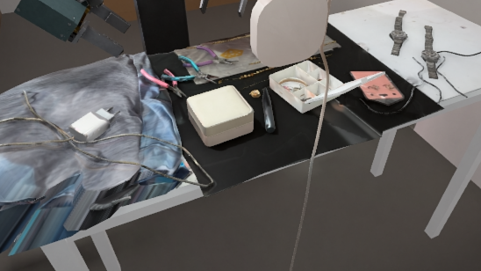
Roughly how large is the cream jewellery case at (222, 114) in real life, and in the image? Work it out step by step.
Real span ≈ 11.2 cm
Opposite edges: (192, 124), (250, 105)
Apparent span = √((250 - 192)² + (124 - 105)²) = 61 px
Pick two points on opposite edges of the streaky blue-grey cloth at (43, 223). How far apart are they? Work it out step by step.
Real span ≈ 5.2 cm
Opposite edges: (35, 210), (55, 241)
Apparent span = √((55 - 35)² + (241 - 210)²) = 37 px
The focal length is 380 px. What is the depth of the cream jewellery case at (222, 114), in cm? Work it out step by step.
Depth = focal length × real span / apparent span = 380 × 11.2 / 61 = 69.8 cm
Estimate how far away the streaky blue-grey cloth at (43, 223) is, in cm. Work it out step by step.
Depth = focal length × real span / apparent span = 380 × 5.2 / 37 = 53.4 cm
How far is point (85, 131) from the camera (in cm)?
60.5
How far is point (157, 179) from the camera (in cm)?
59.9
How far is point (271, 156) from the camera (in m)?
0.657
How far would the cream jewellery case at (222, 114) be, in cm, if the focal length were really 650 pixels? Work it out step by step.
Depth = focal length × real span / apparent span = 650 × 11.2 / 61 = 119.3 cm
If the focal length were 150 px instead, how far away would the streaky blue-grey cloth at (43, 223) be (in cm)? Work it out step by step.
Depth = focal length × real span / apparent span = 150 × 5.2 / 37 = 21.1 cm
